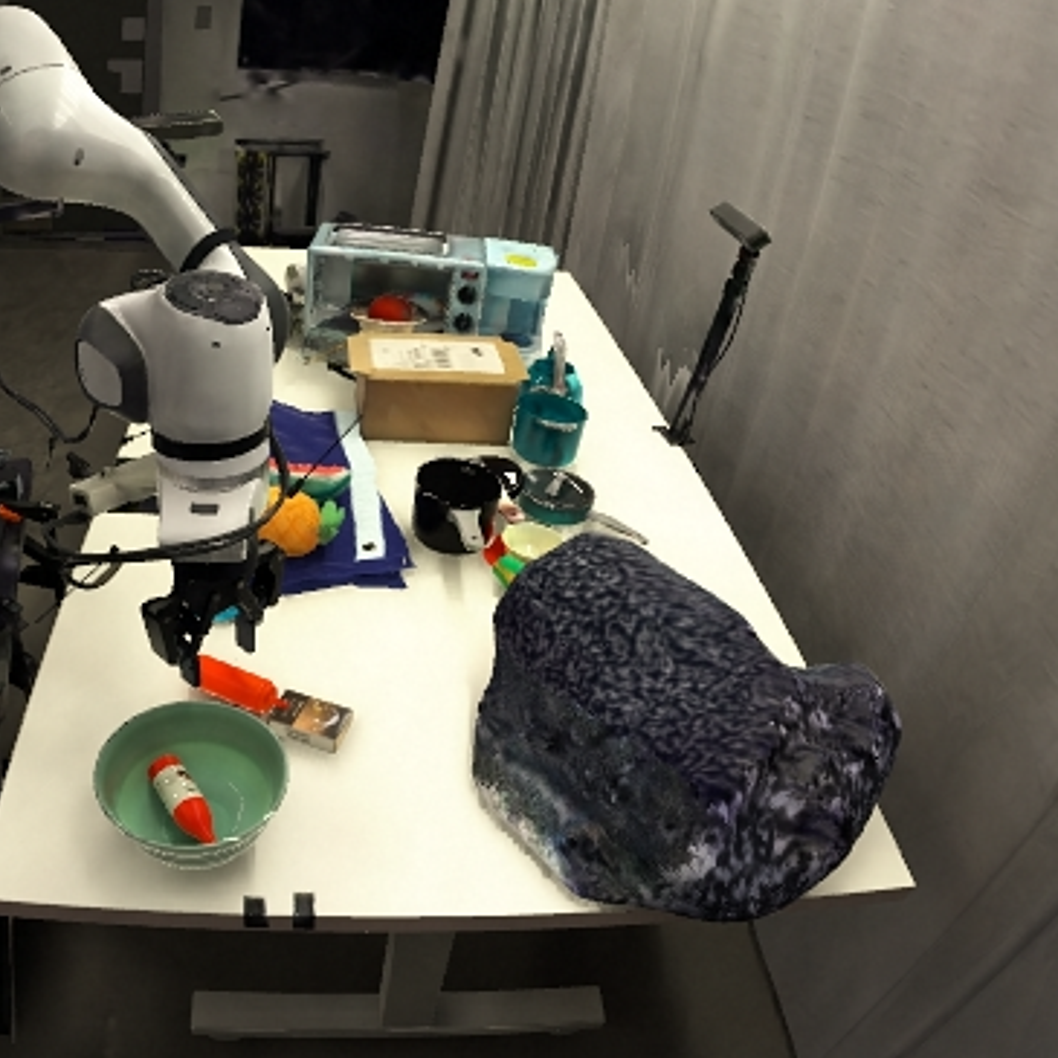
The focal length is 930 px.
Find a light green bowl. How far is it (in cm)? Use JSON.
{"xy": [215, 731], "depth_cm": 82.4}
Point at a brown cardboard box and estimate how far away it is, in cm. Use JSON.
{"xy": [485, 392], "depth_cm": 137.0}
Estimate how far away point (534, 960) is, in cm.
160.1
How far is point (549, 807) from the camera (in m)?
0.835
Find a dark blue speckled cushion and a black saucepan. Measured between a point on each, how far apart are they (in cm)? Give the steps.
Dark blue speckled cushion: pixel (746, 789), depth ≈ 76.4 cm
Black saucepan: pixel (439, 511), depth ≈ 114.2 cm
Offset across the image ≈ 39.1 cm
Depth offset = 114.2 - 76.4 = 37.8 cm
Straight-line distance = √(offset across the image² + depth offset²) = √(39.1² + 37.8²) = 54.4 cm
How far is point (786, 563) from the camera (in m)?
1.610
